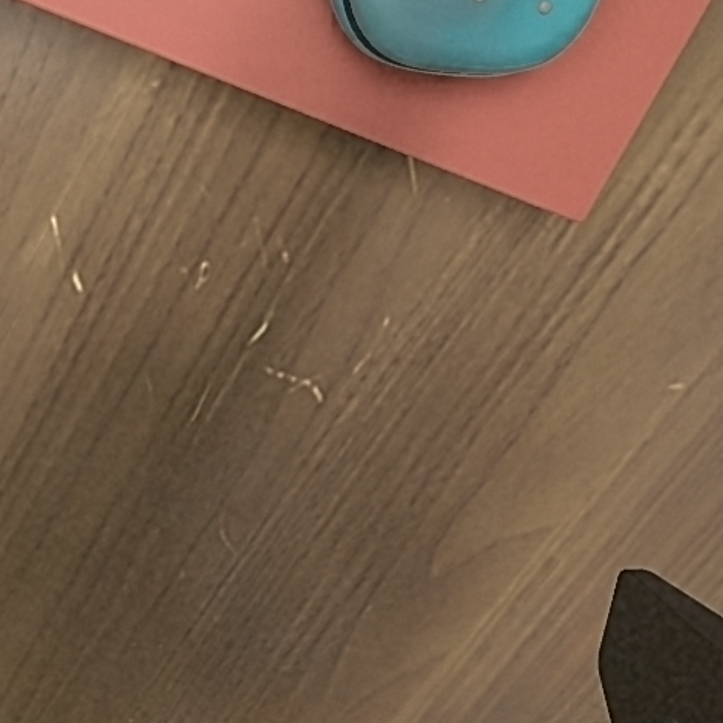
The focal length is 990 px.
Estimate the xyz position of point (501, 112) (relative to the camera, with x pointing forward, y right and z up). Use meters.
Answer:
(0.223, 0.031, 0.056)

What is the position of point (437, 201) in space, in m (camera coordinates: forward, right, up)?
(0.270, 0.020, 0.044)

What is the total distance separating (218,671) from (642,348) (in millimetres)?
170

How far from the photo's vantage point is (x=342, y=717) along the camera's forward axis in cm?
35.4

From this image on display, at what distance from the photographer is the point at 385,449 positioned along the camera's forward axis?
0.306 m

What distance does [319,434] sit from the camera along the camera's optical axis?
300 millimetres

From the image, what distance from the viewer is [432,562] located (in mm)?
327

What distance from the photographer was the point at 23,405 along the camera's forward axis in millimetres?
284

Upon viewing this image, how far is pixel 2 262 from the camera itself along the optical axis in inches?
10.31

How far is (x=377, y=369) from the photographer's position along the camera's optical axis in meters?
0.293

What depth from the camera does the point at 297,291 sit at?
27.8cm

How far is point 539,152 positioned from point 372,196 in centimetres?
5.4

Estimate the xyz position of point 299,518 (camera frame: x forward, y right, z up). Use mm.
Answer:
(314, -20, -47)

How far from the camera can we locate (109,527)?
0.307 metres

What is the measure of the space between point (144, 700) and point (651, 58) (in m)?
0.255
